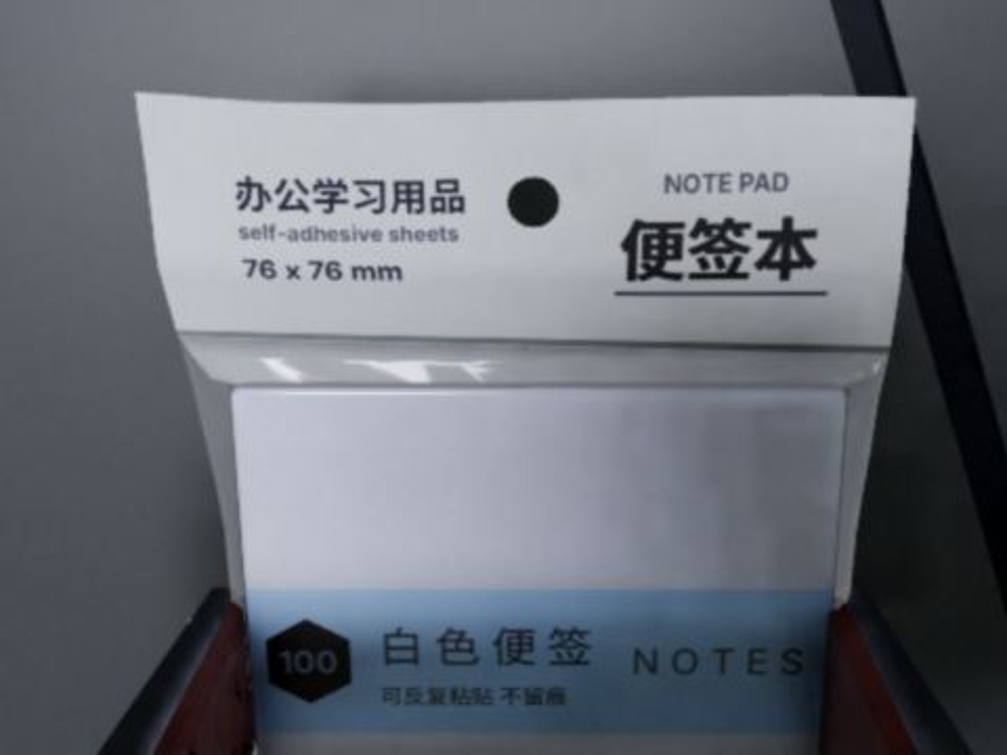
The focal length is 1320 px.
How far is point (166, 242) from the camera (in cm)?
15.7
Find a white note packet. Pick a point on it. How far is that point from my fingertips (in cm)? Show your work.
Where the fingertips would meet: pixel (539, 664), depth ~ 18.2 cm
White note packet: pixel (628, 437), depth ~ 16.7 cm
Forward = object depth - fingertip depth = 16.7 - 18.2 = -1.5 cm
Right of the fingertips ~ 1.1 cm
Down from the fingertips ~ -3.2 cm
Distance = sqrt(forward**2 + right**2 + down**2) = sqrt((-1.5)**2 + 1.1**2 + (-3.2)**2) = 3.7 cm
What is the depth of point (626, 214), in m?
0.156
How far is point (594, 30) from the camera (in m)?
0.229
